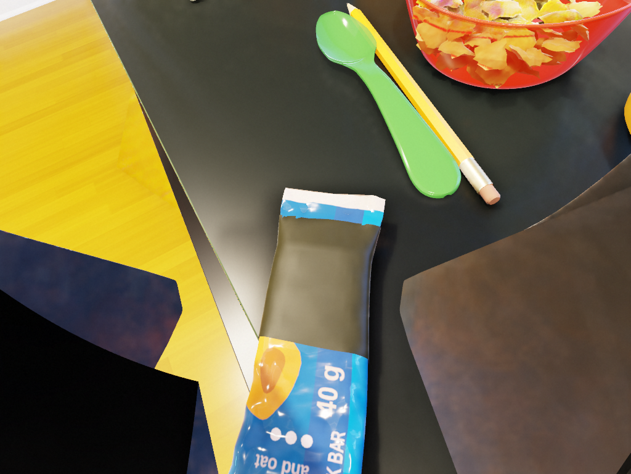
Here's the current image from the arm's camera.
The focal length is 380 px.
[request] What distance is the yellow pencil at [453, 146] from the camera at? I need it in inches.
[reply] about 7.3 inches
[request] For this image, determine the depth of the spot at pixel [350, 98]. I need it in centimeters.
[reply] about 22.1 centimeters
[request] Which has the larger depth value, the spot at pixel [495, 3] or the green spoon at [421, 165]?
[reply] the spot at pixel [495, 3]
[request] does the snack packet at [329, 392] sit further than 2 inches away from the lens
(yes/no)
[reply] yes
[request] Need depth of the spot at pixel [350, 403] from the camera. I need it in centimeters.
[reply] about 12.3 centimeters
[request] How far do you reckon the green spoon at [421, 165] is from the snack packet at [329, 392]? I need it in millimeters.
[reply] about 111 millimeters
